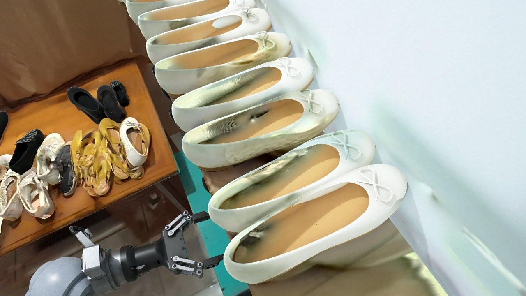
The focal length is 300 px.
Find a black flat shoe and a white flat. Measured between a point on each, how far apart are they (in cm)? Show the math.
Black flat shoe: pixel (115, 115), depth ≈ 126.3 cm
White flat: pixel (282, 177), depth ≈ 43.5 cm
Difference across the image ≈ 66.7 cm
Depth difference = 126.3 − 43.5 = 82.8 cm
Distance = √(difference across the image² + depth difference²) = √(66.7² + 82.8²) = 106.3 cm
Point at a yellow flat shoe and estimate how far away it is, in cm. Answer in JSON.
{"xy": [89, 149], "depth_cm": 120.0}
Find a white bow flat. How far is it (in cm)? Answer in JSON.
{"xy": [126, 130], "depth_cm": 119.3}
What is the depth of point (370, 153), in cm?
41.8
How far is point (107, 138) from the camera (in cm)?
116.5
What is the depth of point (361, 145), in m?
0.418
